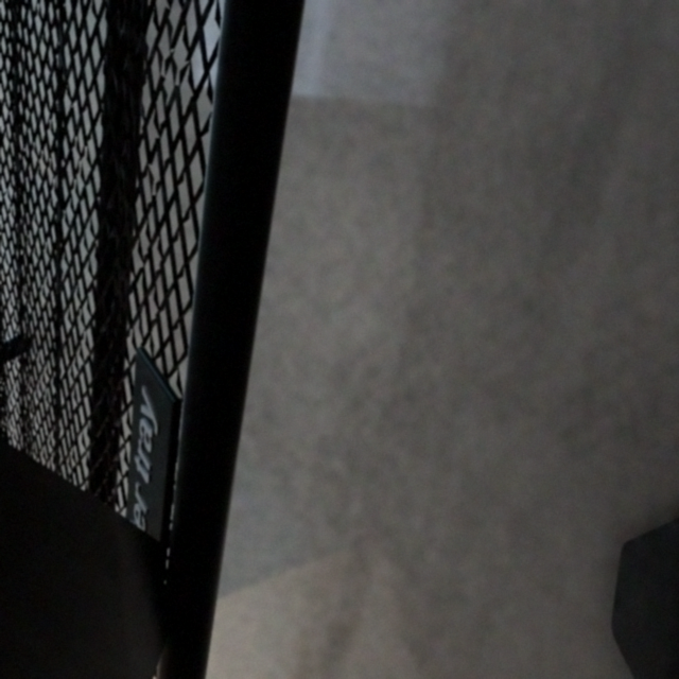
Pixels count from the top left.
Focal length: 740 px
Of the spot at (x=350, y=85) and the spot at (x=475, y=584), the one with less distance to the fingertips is the spot at (x=475, y=584).
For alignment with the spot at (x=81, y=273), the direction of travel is left.
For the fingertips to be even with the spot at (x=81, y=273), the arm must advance 1.3 inches.
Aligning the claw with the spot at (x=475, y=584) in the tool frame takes 0.6 inches right and 0.7 inches down.
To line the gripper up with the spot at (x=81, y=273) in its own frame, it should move 1.7 inches left and 1.1 inches up.
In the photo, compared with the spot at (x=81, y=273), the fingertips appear lower.
